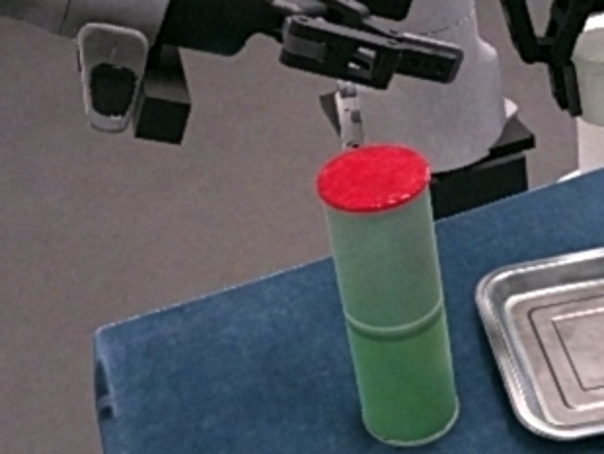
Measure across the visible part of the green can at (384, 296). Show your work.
Actual size ~ 6.5 cm
Edge pixels: (343, 305), (441, 286)
Apparent size = sqrt((441 - 343)**2 + (305 - 286)**2) = 100 px
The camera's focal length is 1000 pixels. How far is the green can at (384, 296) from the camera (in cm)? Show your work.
Depth = focal length * actual size / apparent size = 1000 * 6.5 / 100 = 65.0 cm
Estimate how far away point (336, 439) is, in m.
0.70
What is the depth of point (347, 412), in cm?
71.9
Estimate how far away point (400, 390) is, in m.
0.66
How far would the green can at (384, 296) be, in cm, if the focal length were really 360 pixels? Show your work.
Depth = focal length * actual size / apparent size = 360 * 6.5 / 100 = 23.4 cm
